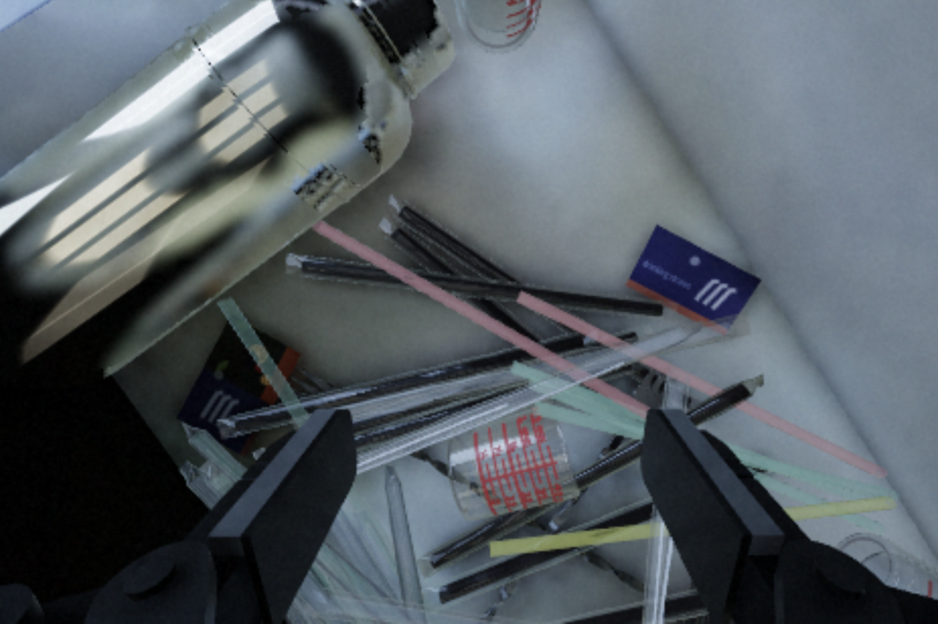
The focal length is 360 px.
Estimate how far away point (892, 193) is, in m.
0.115
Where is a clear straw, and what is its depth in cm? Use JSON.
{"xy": [497, 408], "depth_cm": 16.1}
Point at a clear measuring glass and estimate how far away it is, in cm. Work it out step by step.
Location: (477, 462)
Opposite edges: (449, 480), (566, 447)
Size in pixels = √((566 - 449)² + (480 - 447)²) = 122 px
Actual size ≈ 5.1 cm
Distance = focal length · actual size / size in pixels = 360 · 5.1 / 122 = 15.0 cm
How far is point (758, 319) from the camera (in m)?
0.193
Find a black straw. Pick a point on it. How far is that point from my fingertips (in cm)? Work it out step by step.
Where the fingertips would meet: pixel (498, 433), depth ≈ 9.7 cm
Black straw: pixel (430, 258), depth ≈ 18.1 cm
Ahead = object depth - fingertip depth = 18.1 - 9.7 = 8.4 cm
Right of the fingertips ≈ -3.5 cm
Down from the fingertips ≈ -5.6 cm
Total distance = √(ahead² + right² + down²) = √(8.4² + (-3.5)² + (-5.6)²) = 10.7 cm
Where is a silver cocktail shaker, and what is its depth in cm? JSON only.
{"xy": [213, 211], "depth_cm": 12.5}
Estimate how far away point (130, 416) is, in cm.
18.4
